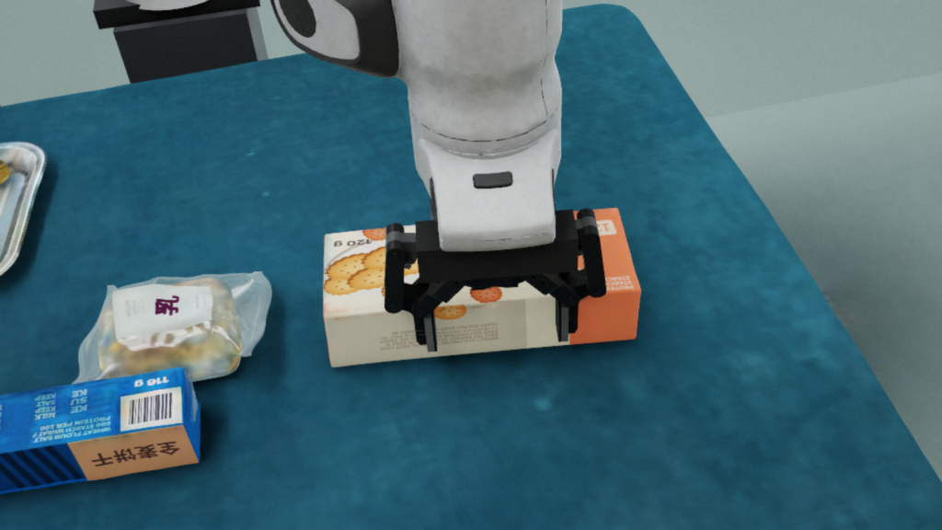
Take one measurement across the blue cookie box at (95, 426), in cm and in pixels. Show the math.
Real span ≈ 6.6 cm
Endpoints: (89, 381), (104, 478)
Span in pixels = sqrt((104 - 89)^2 + (478 - 381)^2) = 98 px
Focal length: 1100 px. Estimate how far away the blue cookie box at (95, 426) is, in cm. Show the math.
Depth = focal length * real span / span in pixels = 1100 * 6.6 / 98 = 74.1 cm
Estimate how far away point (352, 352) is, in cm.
79.7
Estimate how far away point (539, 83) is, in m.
0.596
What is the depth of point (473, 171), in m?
0.605
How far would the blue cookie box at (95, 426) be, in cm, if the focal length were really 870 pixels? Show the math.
Depth = focal length * real span / span in pixels = 870 * 6.6 / 98 = 58.6 cm
